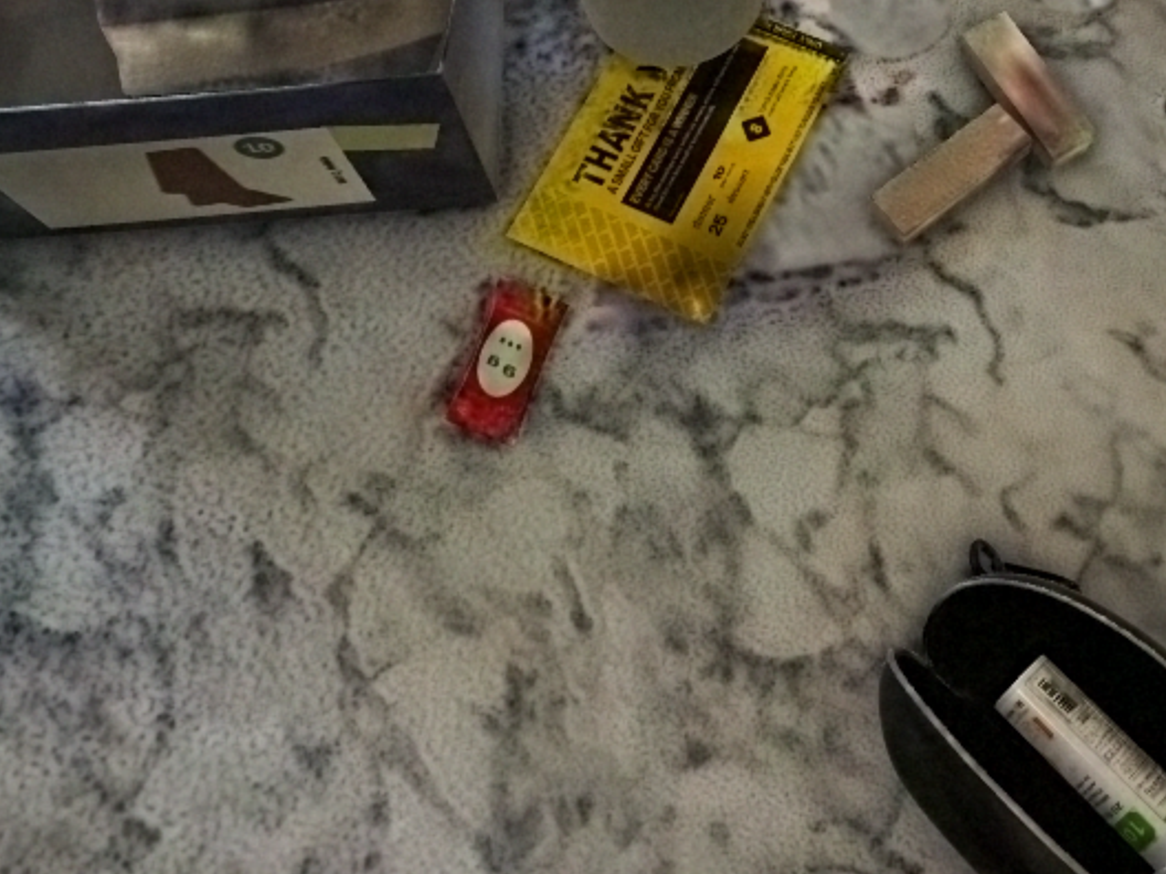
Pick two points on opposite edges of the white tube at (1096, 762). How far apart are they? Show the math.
Physical span ~ 2.8 cm
Opposite edges: (1073, 786), (1126, 733)
Apparent span = sqrt((1126 - 1073)**2 + (786 - 733)**2) = 75 px
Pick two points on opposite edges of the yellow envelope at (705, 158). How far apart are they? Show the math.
Physical span ~ 10.2 cm
Opposite edges: (588, 97), (774, 194)
Apparent span = sqrt((774 - 588)**2 + (194 - 97)**2) = 210 px
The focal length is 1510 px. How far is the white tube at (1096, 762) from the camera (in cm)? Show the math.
Depth = focal length * physical span / apparent span = 1510 * 2.8 / 75 = 56.4 cm
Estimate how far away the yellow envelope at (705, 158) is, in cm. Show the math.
Depth = focal length * physical span / apparent span = 1510 * 10.2 / 210 = 73.3 cm
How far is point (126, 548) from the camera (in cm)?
64.1
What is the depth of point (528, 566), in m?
0.631
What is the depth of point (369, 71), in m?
0.630
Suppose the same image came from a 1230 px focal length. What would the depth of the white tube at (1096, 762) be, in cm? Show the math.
Depth = focal length * physical span / apparent span = 1230 * 2.8 / 75 = 45.9 cm
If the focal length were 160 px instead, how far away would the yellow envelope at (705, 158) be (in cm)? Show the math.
Depth = focal length * physical span / apparent span = 160 * 10.2 / 210 = 7.8 cm
